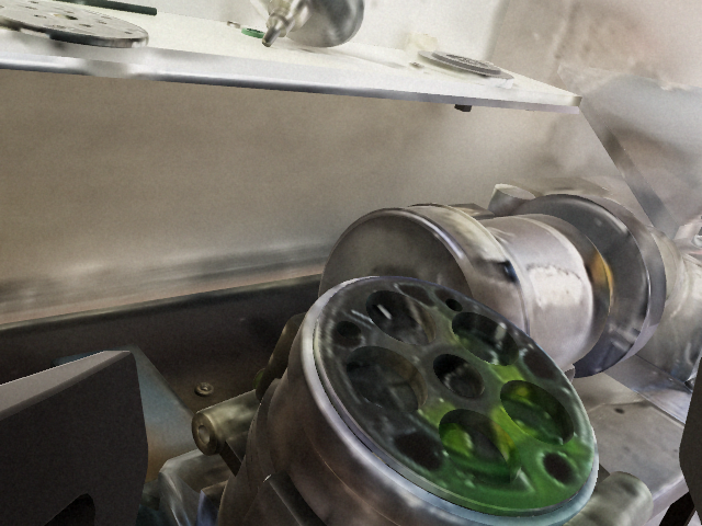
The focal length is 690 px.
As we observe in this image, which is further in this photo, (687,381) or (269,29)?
(687,381)

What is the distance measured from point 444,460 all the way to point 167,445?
28.6 centimetres

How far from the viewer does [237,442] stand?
278 mm

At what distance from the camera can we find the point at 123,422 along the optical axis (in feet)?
0.217

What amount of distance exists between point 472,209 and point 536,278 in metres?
0.091

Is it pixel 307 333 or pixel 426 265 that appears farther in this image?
pixel 426 265

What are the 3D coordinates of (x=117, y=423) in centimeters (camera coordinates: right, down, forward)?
(-2.2, 1.5, 6.5)

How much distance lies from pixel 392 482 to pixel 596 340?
0.460 m

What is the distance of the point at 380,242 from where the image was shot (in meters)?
0.517

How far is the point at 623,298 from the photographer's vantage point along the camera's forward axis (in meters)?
0.628

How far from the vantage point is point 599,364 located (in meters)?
0.651

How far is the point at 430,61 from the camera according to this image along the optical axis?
25.98 inches

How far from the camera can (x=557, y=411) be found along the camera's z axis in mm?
247

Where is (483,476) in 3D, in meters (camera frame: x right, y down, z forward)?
(0.041, 0.065, 0.212)

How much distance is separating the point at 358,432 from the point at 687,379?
739 millimetres

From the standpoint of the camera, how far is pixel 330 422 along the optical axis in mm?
201

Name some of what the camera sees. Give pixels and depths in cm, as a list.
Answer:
- grey perforated metal plate (88,22): 40.6 cm

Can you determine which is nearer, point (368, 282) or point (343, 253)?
point (368, 282)
